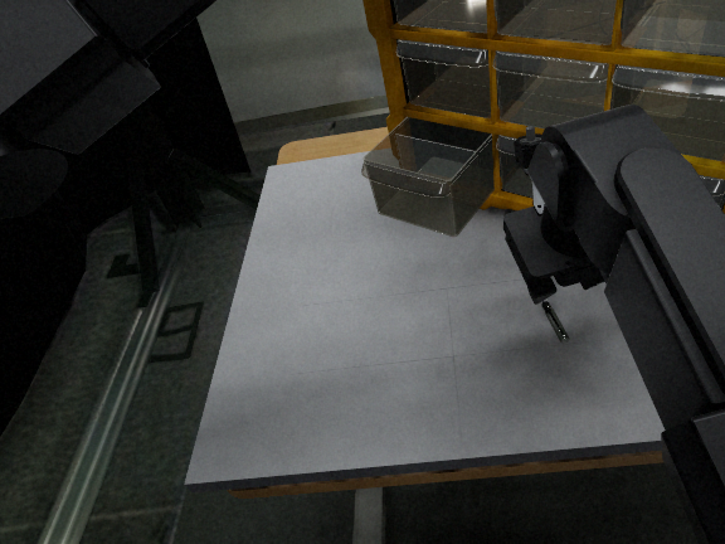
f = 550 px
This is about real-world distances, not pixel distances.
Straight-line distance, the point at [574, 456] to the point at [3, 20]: 0.51 meters.
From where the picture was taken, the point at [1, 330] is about 1.37 meters away.
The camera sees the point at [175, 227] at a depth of 1.88 meters.
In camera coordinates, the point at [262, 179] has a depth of 1.98 meters.
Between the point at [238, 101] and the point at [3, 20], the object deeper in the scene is the point at [238, 101].
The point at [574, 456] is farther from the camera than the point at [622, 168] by 0.15 meters.
